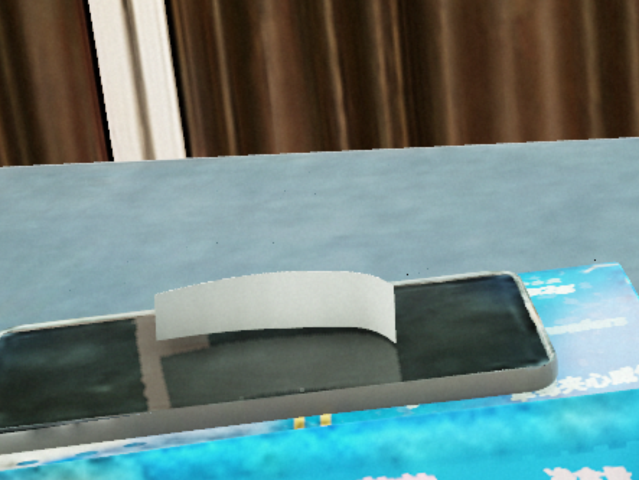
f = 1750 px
Comparing how far pixel column 470, row 303 and pixel column 284, row 6 are from the camera, the nearer is pixel column 470, row 303.
Pixel column 139, row 415 sits 48.2 centimetres from the camera.
Of pixel column 636, row 36 and the black smartphone seen at column 117, row 398, the more distant from the viewpoint is pixel column 636, row 36.
